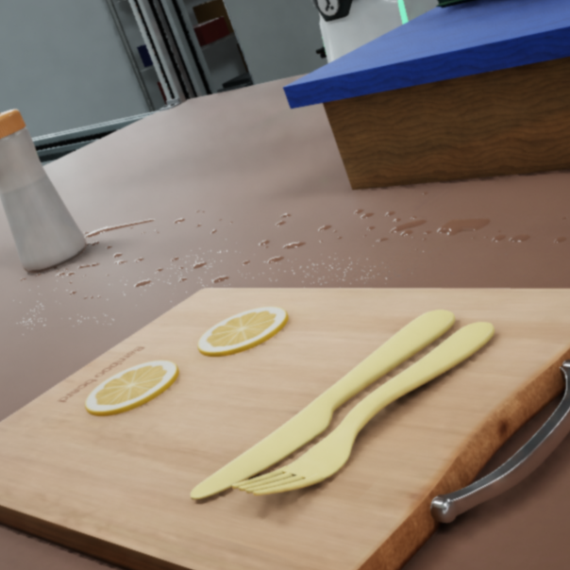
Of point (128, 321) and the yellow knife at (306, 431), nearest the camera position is the yellow knife at (306, 431).
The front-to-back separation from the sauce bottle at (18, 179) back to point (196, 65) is 918 mm.
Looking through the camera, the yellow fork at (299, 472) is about 425 mm away.
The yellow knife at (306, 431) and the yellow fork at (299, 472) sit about 36 mm from each other.
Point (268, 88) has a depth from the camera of 1698 mm.
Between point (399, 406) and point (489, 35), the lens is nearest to point (399, 406).
